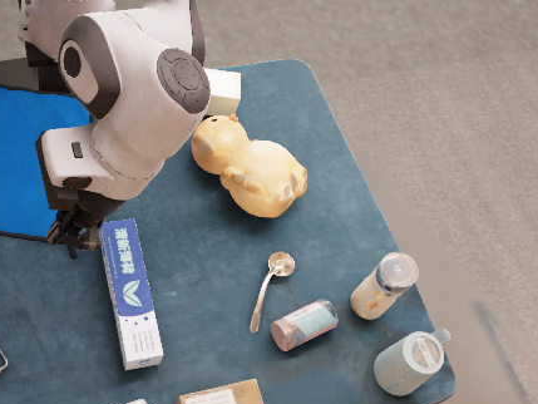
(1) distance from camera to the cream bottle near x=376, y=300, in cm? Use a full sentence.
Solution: From where the picture was taken, the cream bottle near x=376, y=300 is about 116.1cm away.
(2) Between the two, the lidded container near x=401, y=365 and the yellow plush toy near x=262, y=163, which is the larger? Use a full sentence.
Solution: Between the yellow plush toy near x=262, y=163 and the lidded container near x=401, y=365, the bigger item is the yellow plush toy.
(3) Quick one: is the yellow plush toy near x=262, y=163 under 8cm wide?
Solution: No.
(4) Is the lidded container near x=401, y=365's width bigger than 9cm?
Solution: No.
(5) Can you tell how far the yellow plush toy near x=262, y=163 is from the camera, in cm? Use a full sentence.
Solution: From the look of it, the yellow plush toy near x=262, y=163 is 119.2cm from the camera.
